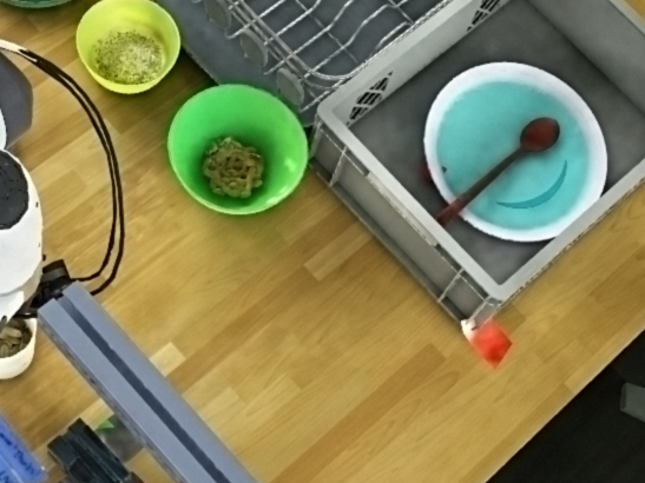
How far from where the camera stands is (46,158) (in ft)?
5.20

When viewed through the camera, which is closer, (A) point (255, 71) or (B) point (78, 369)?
(B) point (78, 369)

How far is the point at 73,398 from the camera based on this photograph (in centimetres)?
148.5

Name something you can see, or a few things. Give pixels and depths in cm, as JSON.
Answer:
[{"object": "light blue plate", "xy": [467, 119], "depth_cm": 167.1}, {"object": "bright green bowl", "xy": [230, 108], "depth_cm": 160.9}]

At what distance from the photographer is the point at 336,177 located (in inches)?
63.34

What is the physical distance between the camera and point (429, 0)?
1.71m

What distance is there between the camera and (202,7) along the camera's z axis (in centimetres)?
166.6

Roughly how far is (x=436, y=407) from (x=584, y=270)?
0.833ft

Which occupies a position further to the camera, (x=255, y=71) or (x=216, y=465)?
(x=255, y=71)

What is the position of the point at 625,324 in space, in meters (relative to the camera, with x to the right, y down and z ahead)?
(0.353, 0.097, 1.630)

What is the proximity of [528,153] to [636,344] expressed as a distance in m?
0.89

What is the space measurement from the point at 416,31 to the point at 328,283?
304 millimetres

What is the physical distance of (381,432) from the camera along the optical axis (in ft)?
5.02

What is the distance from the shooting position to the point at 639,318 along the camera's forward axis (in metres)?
1.64

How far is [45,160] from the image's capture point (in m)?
1.58

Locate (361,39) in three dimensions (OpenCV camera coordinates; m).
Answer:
(0.047, -0.243, 1.679)

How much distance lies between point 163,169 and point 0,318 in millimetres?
426
